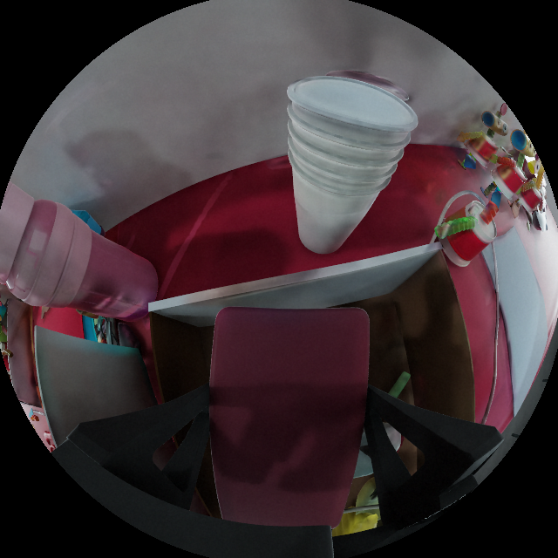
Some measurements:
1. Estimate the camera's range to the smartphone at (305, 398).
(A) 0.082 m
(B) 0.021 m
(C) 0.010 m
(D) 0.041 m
(A)
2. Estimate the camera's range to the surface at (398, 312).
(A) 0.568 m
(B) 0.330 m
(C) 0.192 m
(C)
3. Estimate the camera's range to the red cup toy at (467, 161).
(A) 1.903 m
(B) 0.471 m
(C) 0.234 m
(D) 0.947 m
(C)
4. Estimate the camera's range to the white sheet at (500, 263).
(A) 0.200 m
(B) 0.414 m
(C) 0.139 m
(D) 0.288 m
(A)
